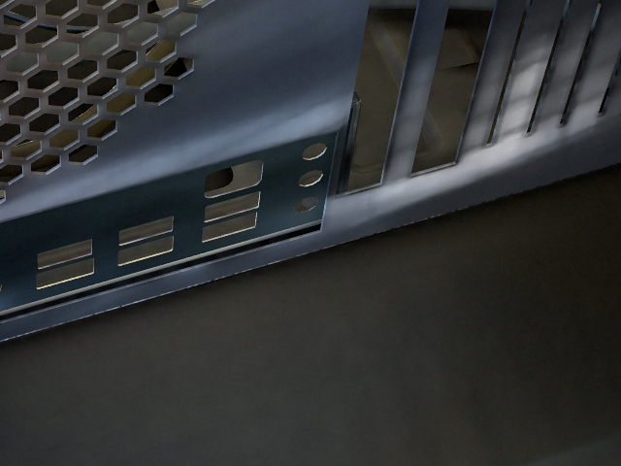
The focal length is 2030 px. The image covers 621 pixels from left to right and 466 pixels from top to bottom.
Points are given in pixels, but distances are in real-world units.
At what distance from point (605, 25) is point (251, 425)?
0.127 metres

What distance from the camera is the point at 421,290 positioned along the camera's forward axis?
0.512 meters

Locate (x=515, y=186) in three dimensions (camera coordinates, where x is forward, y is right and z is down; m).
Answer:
(0.523, 0.053, -0.012)

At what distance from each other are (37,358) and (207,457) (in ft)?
0.162

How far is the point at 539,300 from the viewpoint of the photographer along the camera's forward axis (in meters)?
0.512

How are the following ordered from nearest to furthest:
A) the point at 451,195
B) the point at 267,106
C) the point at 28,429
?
the point at 267,106
the point at 28,429
the point at 451,195

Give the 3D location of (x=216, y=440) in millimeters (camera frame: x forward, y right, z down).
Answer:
(484, -22, 49)

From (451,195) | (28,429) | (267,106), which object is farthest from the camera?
(451,195)

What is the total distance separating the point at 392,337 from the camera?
50.3 cm

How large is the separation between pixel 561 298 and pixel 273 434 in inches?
3.30

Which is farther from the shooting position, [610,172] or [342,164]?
[610,172]

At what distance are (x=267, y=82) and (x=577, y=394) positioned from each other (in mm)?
118

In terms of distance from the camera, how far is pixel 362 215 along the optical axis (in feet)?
1.656

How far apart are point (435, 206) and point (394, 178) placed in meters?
0.023

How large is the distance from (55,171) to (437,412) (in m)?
0.116

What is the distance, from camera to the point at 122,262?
1.631 ft

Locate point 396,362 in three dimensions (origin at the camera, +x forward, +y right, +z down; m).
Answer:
(0.499, 0.021, 0.032)

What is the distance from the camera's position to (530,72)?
0.480 meters

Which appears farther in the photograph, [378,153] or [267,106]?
[378,153]

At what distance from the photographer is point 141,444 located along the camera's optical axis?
18.96 inches

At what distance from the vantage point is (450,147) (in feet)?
1.726

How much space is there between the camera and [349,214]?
1.647ft
